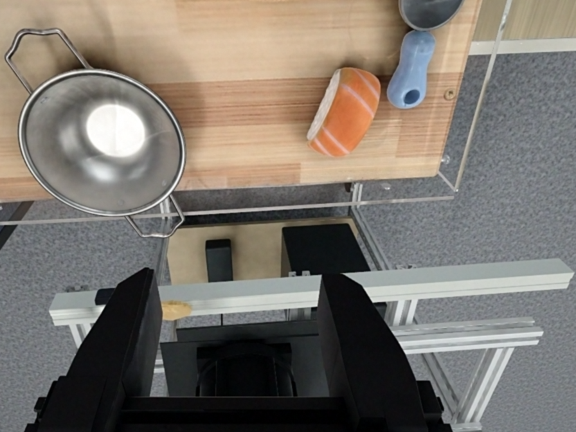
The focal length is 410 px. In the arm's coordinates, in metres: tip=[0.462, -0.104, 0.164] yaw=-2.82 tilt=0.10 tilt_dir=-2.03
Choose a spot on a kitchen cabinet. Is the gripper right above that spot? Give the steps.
Kitchen cabinet: pixel (535, 45)
Going straight down, the gripper lands at: (228, 119)
Gap right in the image ≈ 0.286 m
Gap up in the image ≈ 0.021 m
Image right, in the arm's axes = (cos(yaw), sin(yaw)) = (cos(-2.82), sin(-2.82)) = (-0.949, -0.316)
Image up, in the arm's axes = (-sin(yaw), cos(yaw)) = (0.316, -0.949)
Move = gap right × image right + gap up × image up = 0.286 × (-0.949, -0.316) + 0.021 × (0.316, -0.949) = (-0.265, -0.110) m
New position = tip + move = (0.462, -0.104) + (-0.265, -0.110) = (0.197, -0.214) m
Length of the move = √((-0.265)² + (-0.110)²) = 0.287 m
Lined up (within 0.02 m)? 0.287 ≥ 0.02, so no
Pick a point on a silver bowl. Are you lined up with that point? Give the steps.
Silver bowl: pixel (116, 119)
Going straight down, the gripper lands at: (228, 119)
Gap right in the image ≈ -0.073 m
Gap up in the image ≈ 0.002 m
Image right, in the arm's axes = (cos(yaw), sin(yaw)) = (cos(-2.82), sin(-2.82)) = (-0.949, -0.316)
Image up, in the arm's axes = (-sin(yaw), cos(yaw)) = (0.316, -0.949)
Move = gap right × image right + gap up × image up = -0.073 × (-0.949, -0.316) + 0.002 × (0.316, -0.949) = (0.070, 0.021) m
New position = tip + move = (0.462, -0.104) + (0.070, 0.021) = (0.532, -0.083) m
Length of the move = √(0.070² + 0.021²) = 0.073 m
Lined up (within 0.02 m)? 0.073 ≥ 0.02, so no
